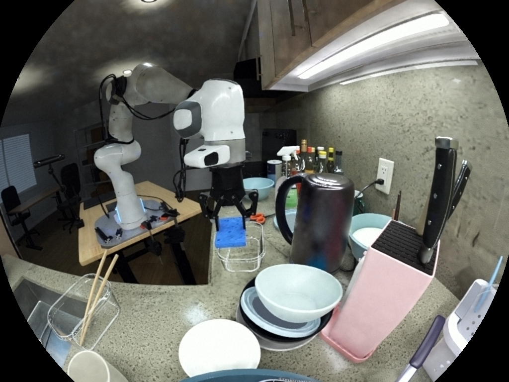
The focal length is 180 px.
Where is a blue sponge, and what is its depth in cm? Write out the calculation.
Position in the image: (229, 231)
Endpoints: (216, 233), (245, 231)
Span in the image = sqrt((245 - 216)^2 + (233 - 231)^2) = 29 px
Physical span: about 7.2 cm
Depth = focal length * physical span / span in the image = 180 * 7.2 / 29 = 44.7 cm
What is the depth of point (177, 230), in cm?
85.7
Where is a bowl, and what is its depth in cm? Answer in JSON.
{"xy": [296, 297], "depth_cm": 29.7}
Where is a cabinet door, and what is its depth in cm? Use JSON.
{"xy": [268, 41], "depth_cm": 69.0}
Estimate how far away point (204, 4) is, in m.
0.897
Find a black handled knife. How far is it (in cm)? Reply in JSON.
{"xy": [445, 153], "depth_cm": 8.9}
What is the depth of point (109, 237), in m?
0.639
